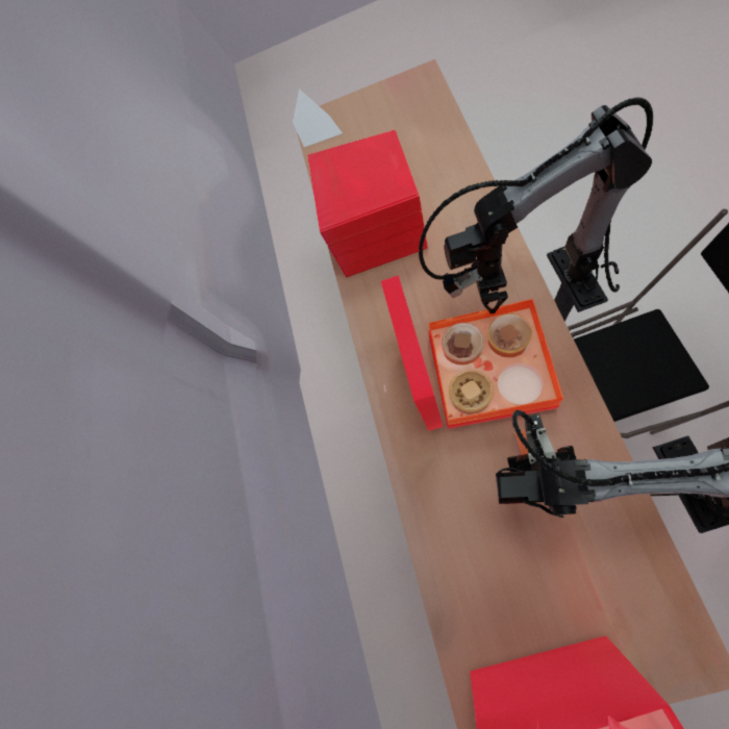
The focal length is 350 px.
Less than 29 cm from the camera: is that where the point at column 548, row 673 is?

no

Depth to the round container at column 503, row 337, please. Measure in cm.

The distance between the lens and the round container at column 503, row 337 is 89.8 cm.

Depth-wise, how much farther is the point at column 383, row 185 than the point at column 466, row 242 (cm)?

The point at column 383, row 185 sits deeper in the scene than the point at column 466, row 242, by 27.1 cm.

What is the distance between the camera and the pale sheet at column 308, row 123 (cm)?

The distance between the lens and the pale sheet at column 308, row 123 is 153.3 cm.

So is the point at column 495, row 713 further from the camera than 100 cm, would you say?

no

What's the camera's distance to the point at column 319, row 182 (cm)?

Judging by eye, the point at column 319, row 182 is 110.7 cm from the camera.

